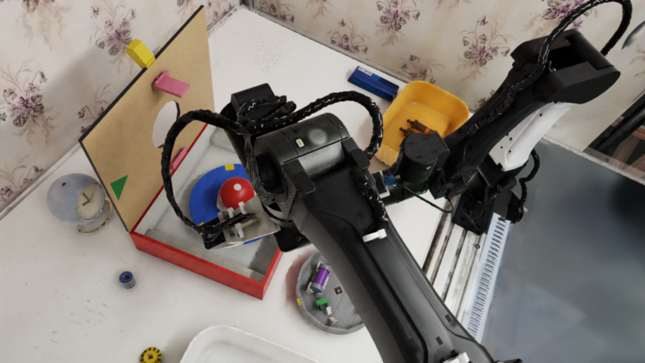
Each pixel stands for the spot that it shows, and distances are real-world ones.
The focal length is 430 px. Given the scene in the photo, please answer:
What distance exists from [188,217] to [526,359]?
67.0 cm

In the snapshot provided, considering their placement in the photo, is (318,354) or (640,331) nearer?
(318,354)

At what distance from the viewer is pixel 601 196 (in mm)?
1001

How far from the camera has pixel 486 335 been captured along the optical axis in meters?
0.778

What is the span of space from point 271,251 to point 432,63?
0.684 m

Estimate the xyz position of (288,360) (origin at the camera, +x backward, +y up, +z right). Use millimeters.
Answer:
(-679, -284, -54)

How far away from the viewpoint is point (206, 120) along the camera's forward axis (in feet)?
1.351

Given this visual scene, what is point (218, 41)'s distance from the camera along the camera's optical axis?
1089 millimetres

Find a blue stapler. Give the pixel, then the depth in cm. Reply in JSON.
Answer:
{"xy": [359, 74], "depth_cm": 105.8}

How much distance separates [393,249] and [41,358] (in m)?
0.631

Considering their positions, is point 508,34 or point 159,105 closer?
point 159,105

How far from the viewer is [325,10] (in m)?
1.166

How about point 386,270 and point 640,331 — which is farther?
point 640,331

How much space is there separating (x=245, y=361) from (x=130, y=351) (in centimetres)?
18.2

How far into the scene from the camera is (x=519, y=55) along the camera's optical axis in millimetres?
606

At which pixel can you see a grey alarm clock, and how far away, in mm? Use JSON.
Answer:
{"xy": [62, 197], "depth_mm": 703}

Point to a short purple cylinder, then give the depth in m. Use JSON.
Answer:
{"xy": [322, 274], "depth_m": 0.748}

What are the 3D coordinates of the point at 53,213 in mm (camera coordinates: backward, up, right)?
(-715, -53, -450)

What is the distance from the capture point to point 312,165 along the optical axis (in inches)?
13.34

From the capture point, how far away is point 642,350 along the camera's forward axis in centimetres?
80.9
